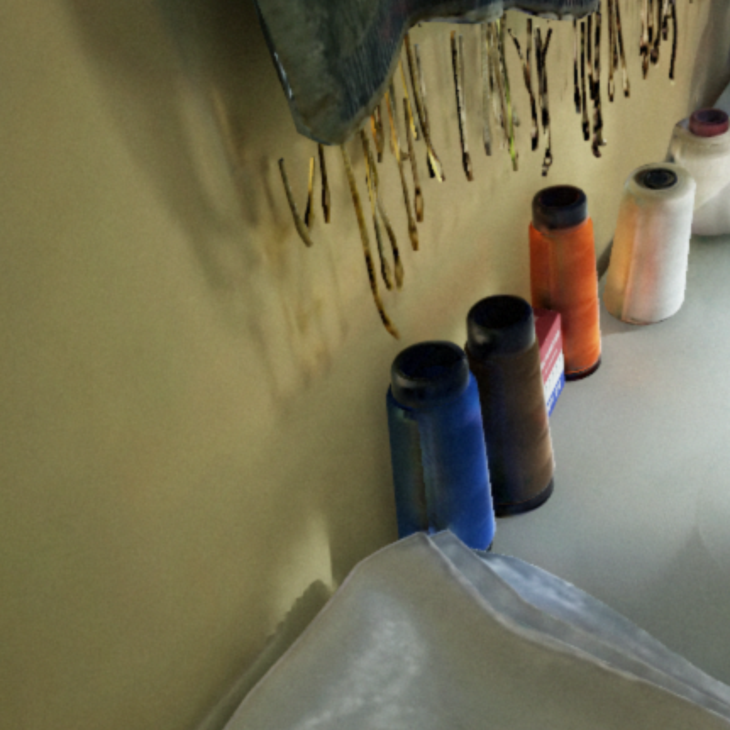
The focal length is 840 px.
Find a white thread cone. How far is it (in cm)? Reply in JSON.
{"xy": [664, 188], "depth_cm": 53.2}
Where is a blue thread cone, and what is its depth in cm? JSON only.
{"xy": [434, 480], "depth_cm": 40.8}
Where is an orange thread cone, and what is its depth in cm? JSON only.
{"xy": [554, 263], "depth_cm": 50.1}
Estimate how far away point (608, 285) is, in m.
0.590
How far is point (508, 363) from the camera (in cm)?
41.1
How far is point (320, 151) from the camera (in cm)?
29.8
